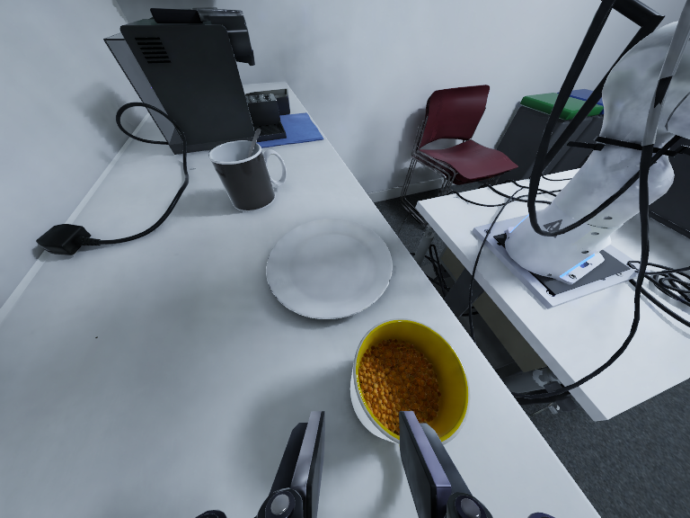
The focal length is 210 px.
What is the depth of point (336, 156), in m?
0.565
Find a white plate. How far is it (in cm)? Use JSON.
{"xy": [322, 259], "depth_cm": 33.2}
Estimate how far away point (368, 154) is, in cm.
156.3
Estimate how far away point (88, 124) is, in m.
0.496
